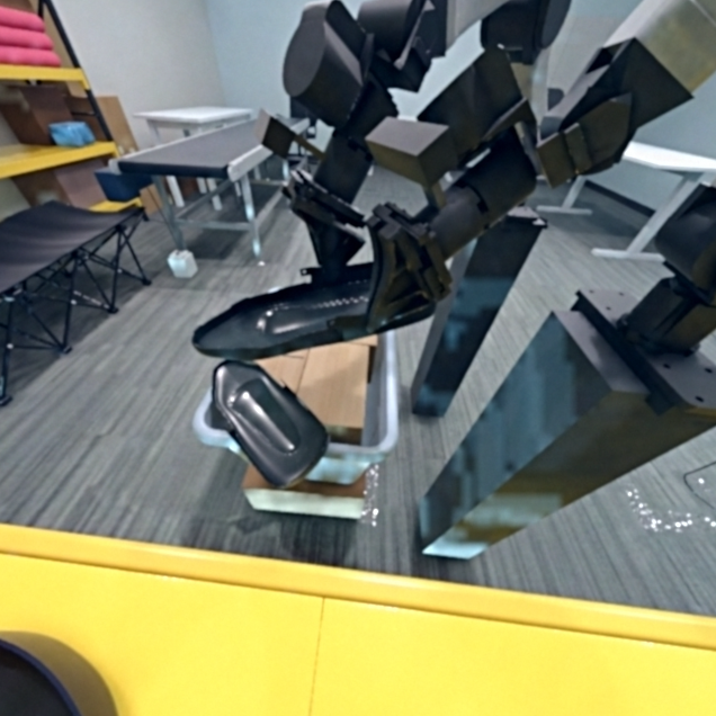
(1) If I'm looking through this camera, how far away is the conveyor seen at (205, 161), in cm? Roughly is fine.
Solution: 147 cm.
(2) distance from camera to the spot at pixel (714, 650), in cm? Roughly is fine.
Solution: 22 cm.
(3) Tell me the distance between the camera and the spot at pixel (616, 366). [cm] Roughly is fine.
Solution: 31 cm.
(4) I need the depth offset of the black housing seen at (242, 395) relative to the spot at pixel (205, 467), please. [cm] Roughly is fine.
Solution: -41 cm.
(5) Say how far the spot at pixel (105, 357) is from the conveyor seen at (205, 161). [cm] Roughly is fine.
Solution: 120 cm.
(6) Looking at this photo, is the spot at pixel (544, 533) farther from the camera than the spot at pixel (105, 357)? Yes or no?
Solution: No.
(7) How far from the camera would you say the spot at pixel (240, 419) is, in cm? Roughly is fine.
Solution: 56 cm.
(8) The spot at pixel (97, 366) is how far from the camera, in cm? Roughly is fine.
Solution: 128 cm.
